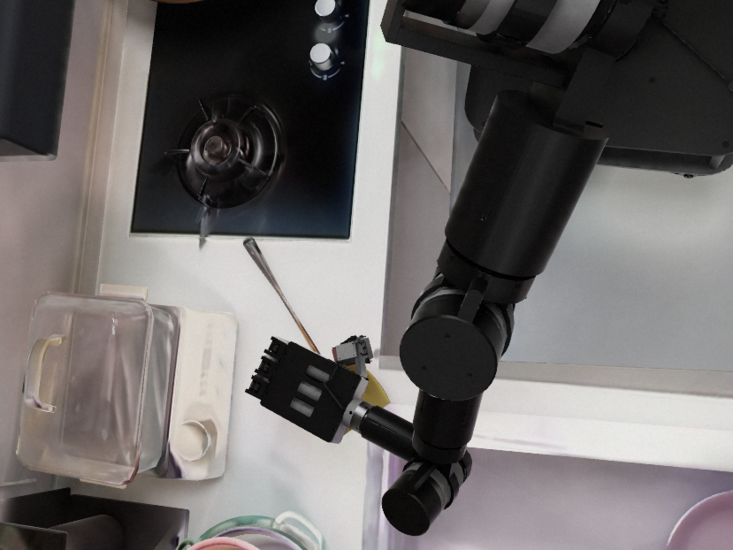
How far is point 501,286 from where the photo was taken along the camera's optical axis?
28.45 inches

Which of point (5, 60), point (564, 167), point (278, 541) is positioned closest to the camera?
point (5, 60)

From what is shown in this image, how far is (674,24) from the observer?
1595 millimetres

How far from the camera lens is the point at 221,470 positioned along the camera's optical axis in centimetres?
128.8

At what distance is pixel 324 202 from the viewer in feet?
4.352

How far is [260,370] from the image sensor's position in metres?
1.150

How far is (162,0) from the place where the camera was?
128.5 cm

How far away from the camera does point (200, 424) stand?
1.224m

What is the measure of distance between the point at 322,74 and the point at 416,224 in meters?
0.399

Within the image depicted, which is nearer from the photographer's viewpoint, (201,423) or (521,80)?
(201,423)

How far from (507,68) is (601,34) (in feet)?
0.255

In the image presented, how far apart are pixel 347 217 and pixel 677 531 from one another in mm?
753

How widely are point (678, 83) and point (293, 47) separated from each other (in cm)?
80.5

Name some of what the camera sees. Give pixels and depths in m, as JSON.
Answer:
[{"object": "clear steamer tier", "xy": [149, 407], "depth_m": 1.168}, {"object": "clear steamer lid", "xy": [60, 433], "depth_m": 1.090}, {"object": "spatula", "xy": [264, 266], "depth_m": 1.316}, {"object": "cream electric steamer", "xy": [198, 443], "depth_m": 1.247}]

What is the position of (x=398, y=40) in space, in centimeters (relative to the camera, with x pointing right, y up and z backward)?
(2.6, 19.1, -61.2)

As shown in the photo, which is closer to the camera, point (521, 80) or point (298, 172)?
point (298, 172)

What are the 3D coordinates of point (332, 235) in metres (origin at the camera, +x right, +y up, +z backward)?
(-0.059, 0.069, -1.312)

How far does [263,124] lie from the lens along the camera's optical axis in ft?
4.526
